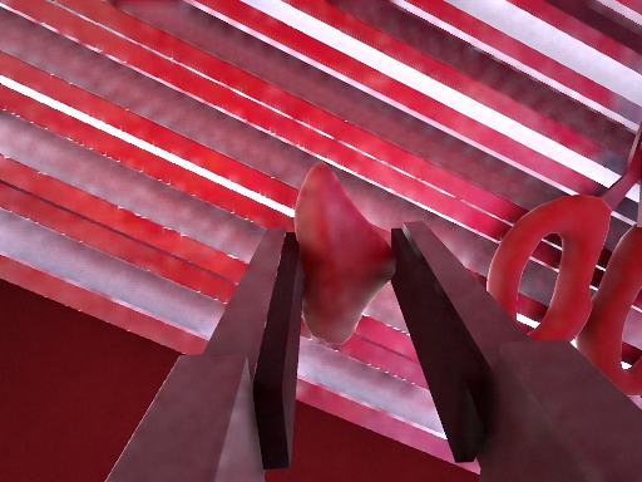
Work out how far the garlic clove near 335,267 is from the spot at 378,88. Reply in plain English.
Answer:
distance from the garlic clove near 335,267 to the spot at 378,88 is roughly 7.3 cm
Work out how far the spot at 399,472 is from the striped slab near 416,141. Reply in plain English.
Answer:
distance from the spot at 399,472 to the striped slab near 416,141 is roughly 14.4 cm
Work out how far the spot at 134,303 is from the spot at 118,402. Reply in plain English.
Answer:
distance from the spot at 134,303 to the spot at 118,402 is roughly 6.4 cm
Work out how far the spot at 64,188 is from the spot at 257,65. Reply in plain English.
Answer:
distance from the spot at 64,188 to the spot at 257,65 is roughly 7.0 cm
